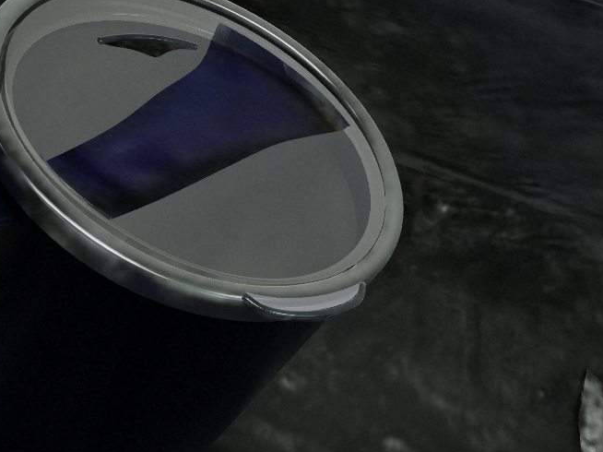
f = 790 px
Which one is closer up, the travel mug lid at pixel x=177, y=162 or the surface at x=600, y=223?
The travel mug lid at pixel x=177, y=162.

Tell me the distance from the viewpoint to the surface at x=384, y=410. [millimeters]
278 mm.

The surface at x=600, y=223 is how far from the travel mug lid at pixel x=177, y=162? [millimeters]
244 mm.

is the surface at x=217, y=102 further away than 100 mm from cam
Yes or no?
Yes.

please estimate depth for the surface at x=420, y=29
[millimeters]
287 mm.

